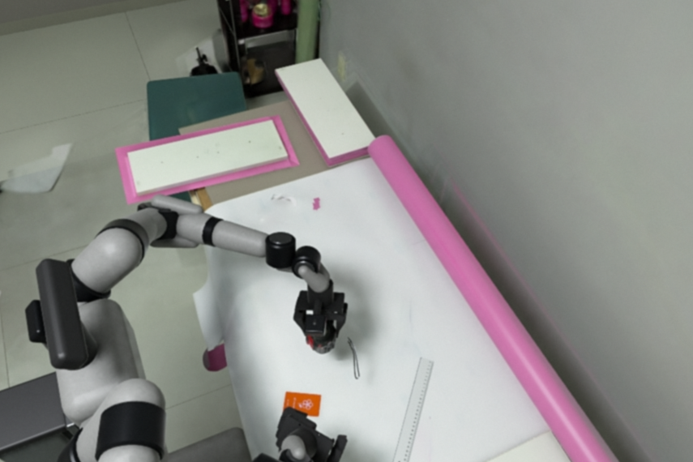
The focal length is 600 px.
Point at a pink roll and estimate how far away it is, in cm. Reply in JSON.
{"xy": [517, 342], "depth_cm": 145.4}
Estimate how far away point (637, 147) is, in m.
1.328
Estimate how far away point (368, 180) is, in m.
1.854
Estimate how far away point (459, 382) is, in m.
1.474
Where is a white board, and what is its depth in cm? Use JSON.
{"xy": [200, 158], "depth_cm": 184.6}
